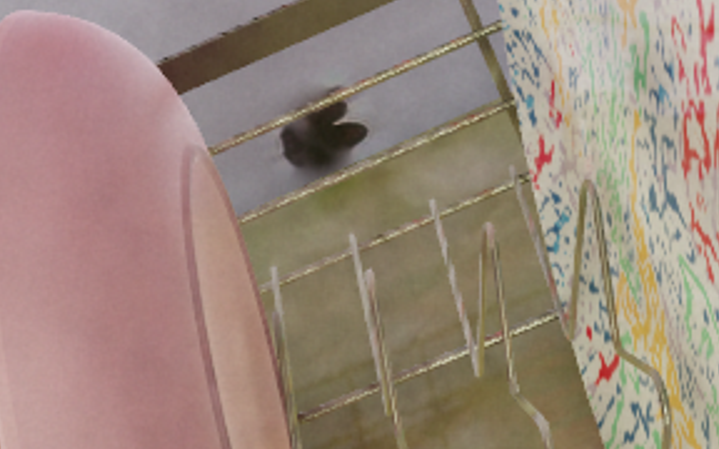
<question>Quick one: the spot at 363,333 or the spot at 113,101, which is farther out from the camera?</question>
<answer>the spot at 363,333</answer>
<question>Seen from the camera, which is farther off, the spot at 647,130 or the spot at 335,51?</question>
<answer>the spot at 335,51</answer>
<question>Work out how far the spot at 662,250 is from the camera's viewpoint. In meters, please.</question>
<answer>0.283 m</answer>
